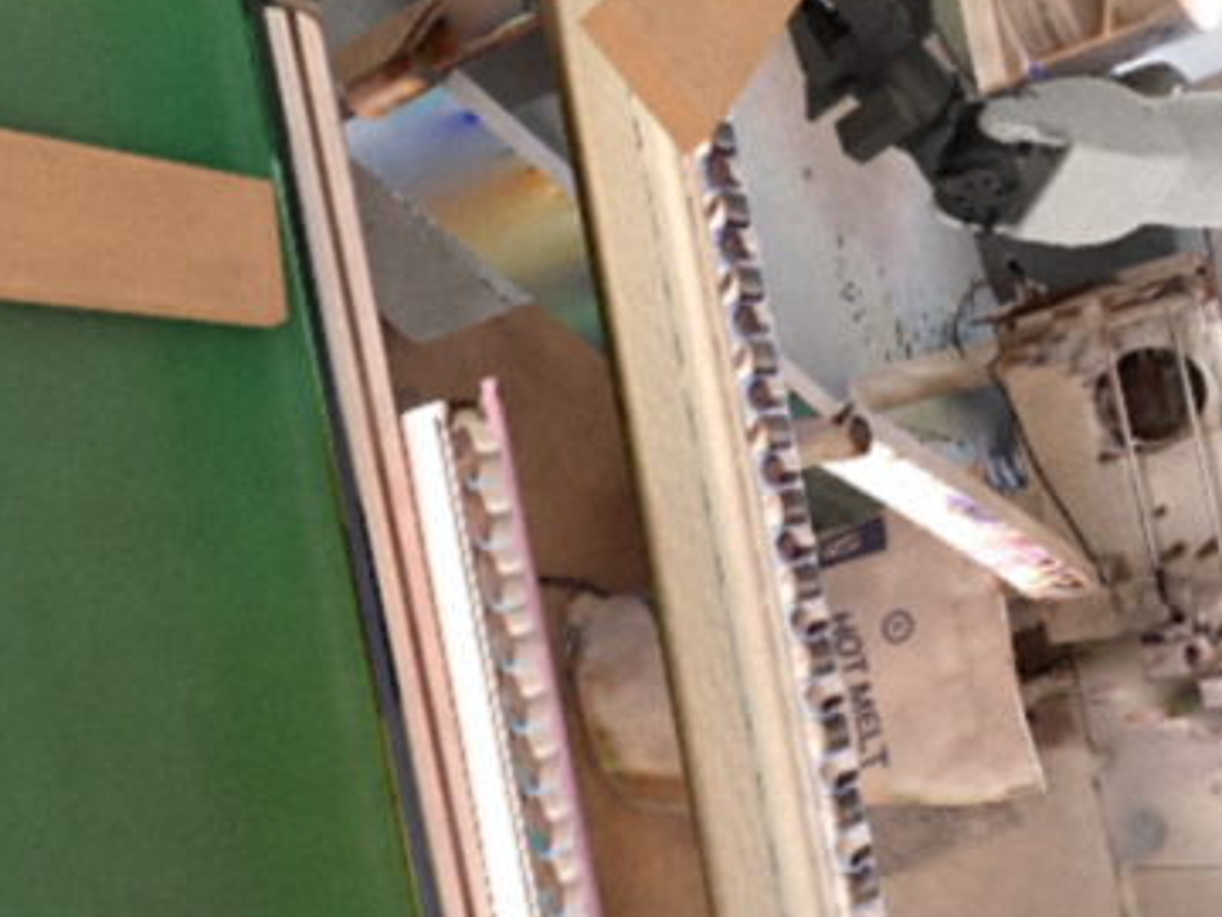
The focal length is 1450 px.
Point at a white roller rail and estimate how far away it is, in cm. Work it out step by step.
Location: (527, 708)
Endpoints: (486, 859), (586, 839)
Apparent size = sqrt((586 - 486)**2 + (859 - 839)**2) = 102 px
True size ~ 6.1 cm
Distance from the camera = focal length * true size / apparent size = 1450 * 6.1 / 102 = 86.7 cm
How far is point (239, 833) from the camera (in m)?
0.757
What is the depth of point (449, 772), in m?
0.856
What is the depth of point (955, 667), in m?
1.962
